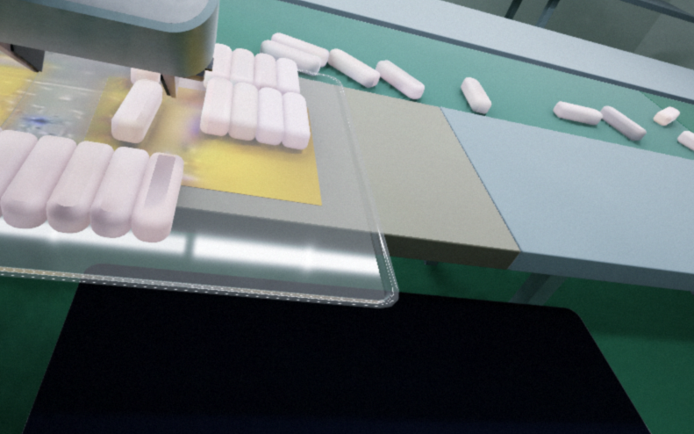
true distance the surface at x=519, y=137 to the pink case @ x=157, y=199 (cm):
58
true distance the surface at x=575, y=247 to the surface at x=620, y=292 (cm):
150
true distance the surface at x=85, y=33 to the surface at x=625, y=96 (cm):
126
true distance the surface at x=383, y=323 to the surface at x=662, y=266 (cm):
39
the surface at x=575, y=247 farther than the pink case @ x=157, y=199 by (cm):
19
depth reading for the surface at x=620, y=292 (cm):
182
proximity winner the surface at x=662, y=266 vs the surface at x=625, y=96:
surface at x=662, y=266
the surface at x=519, y=137 distance from viewpoint (cm):
75
